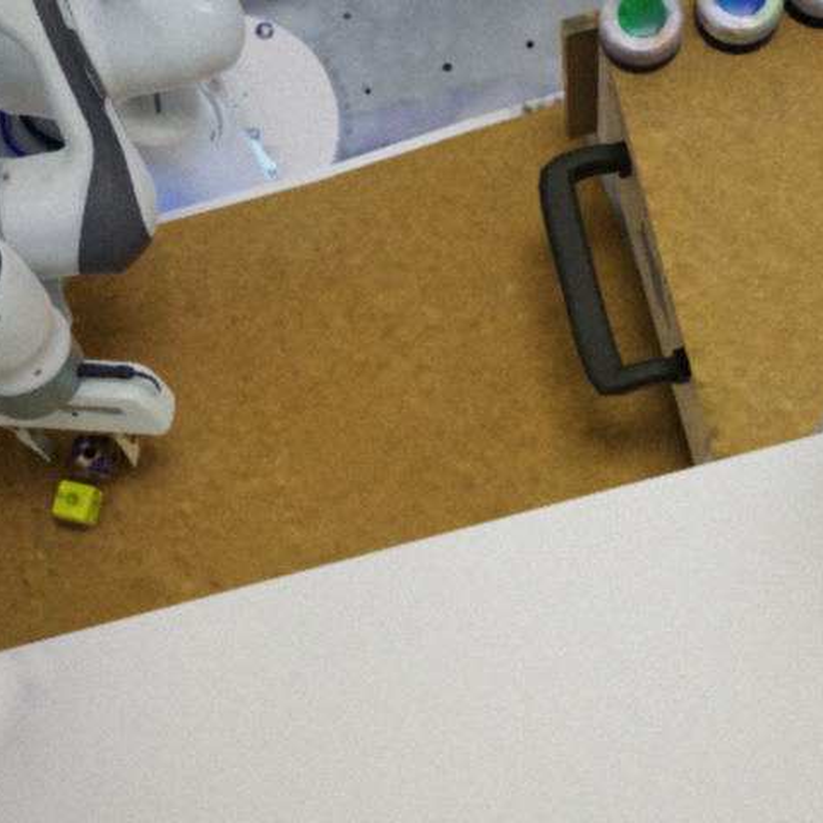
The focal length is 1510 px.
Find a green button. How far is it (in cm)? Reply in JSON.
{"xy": [648, 60], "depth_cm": 123.1}
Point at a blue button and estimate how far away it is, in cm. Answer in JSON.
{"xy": [719, 26], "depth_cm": 122.1}
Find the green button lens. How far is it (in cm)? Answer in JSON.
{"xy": [635, 23], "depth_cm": 122.2}
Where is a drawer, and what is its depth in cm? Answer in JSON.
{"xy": [594, 348], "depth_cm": 127.2}
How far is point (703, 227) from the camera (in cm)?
121.9
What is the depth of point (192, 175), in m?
1.53
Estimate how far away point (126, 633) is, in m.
0.76
